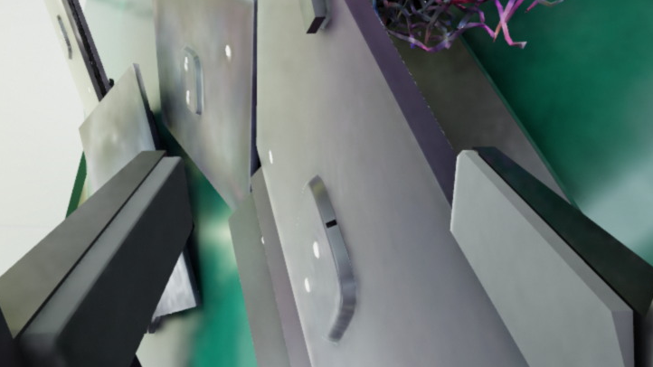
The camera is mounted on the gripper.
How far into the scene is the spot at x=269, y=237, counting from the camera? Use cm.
40.7
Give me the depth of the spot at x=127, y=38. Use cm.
117.8
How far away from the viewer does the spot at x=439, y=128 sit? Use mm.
115
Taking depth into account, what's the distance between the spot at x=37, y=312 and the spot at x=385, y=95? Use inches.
4.1
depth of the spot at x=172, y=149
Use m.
0.778
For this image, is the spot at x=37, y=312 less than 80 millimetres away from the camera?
Yes.
